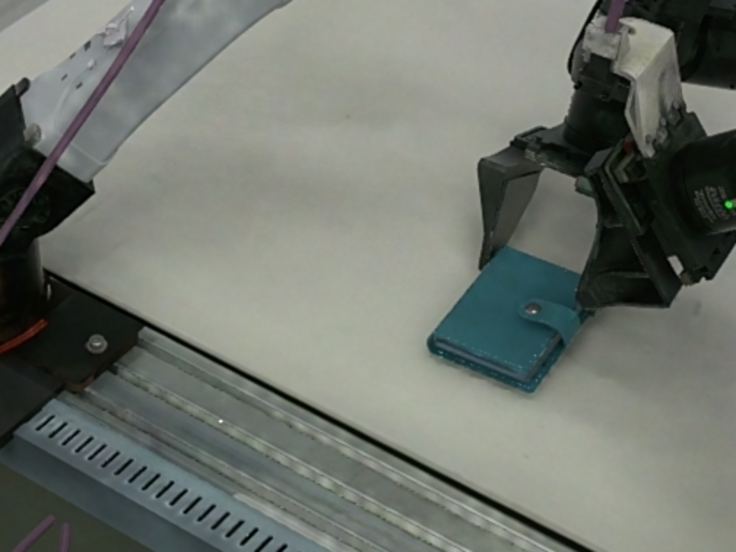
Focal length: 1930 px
- I'm wondering how far the teal card holder at (498, 316) is from the point at (377, 383). I need it in feet.
= 0.3
- Could you estimate how far the teal card holder at (498, 316) is from the camera? I need it in feet.
= 4.3
- Estimate depth: the point at (335, 392). I need it in feet.
= 4.2
